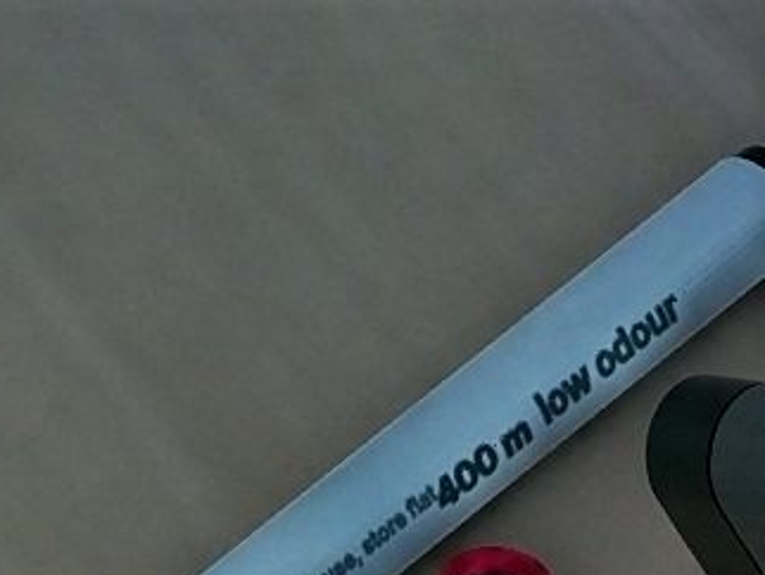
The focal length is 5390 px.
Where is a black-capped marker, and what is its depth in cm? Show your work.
Pixel: (364, 535)
Edges: (448, 378), (524, 472)
Size in pixels = √((524 − 448)² + (472 − 378)²) = 121 px
True size ≈ 1.6 cm
Depth = focal length × true size ÷ size in pixels = 5390 × 1.6 ÷ 121 = 71.3 cm
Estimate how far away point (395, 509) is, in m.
0.679
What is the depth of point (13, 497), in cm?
69.9
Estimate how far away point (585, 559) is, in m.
0.692
